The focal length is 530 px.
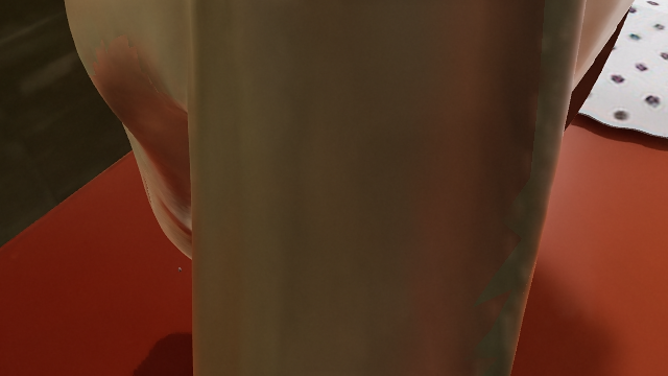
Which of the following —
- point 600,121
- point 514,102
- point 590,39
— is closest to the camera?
point 514,102

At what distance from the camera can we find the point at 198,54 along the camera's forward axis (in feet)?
0.104

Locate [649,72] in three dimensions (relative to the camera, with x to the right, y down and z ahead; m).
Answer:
(0.175, -0.064, 0.296)

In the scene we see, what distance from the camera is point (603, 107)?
284 mm

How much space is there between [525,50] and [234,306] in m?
0.022

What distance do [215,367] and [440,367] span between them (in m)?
0.016

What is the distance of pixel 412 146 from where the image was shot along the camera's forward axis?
24 mm

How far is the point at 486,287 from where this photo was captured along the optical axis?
2.6 centimetres

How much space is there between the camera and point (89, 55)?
64 mm

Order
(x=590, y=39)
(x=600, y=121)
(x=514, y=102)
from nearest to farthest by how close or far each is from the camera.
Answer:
(x=514, y=102)
(x=590, y=39)
(x=600, y=121)

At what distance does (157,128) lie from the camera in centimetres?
6.7

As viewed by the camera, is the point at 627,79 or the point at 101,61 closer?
the point at 101,61

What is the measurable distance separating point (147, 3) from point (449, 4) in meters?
0.033

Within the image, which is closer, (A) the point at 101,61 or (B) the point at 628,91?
(A) the point at 101,61

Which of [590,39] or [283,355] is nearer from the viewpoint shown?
[283,355]

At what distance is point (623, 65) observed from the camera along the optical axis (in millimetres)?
299

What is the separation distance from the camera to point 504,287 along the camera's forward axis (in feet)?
0.084

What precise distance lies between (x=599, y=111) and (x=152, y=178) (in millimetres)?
258

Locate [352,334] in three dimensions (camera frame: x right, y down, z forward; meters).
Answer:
(0.001, 0.008, 0.028)

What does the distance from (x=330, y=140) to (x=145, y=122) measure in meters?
0.048

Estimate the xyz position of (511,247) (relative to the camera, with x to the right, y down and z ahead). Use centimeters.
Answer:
(0.8, 0.3, 2.5)

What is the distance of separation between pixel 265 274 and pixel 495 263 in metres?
0.012

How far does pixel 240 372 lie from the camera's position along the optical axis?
0.105ft
